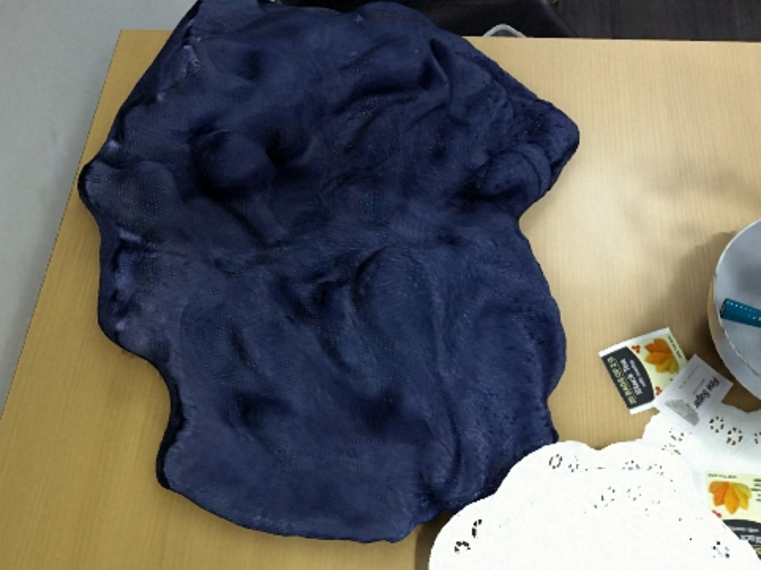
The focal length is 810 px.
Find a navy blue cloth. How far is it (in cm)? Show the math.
Position in the image: (346, 215)
Endpoints: (99, 254), (545, 280)
Size in the image = sqrt((545 - 99)^2 + (280 - 254)^2) = 447 px
Physical size ≈ 37.2 cm
Distance = focal length * physical size / size in the image = 810 * 37.2 / 447 = 67.4 cm
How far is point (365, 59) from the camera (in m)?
0.727
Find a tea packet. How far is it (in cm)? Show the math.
Position in the image: (632, 365)
Endpoints: (615, 385), (681, 350)
Size in the image = sqrt((681 - 615)^2 + (385 - 350)^2) = 75 px
Physical size ≈ 6.4 cm
Distance = focal length * physical size / size in the image = 810 * 6.4 / 75 = 69.1 cm
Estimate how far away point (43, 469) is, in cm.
63.7
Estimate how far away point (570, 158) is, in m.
0.741
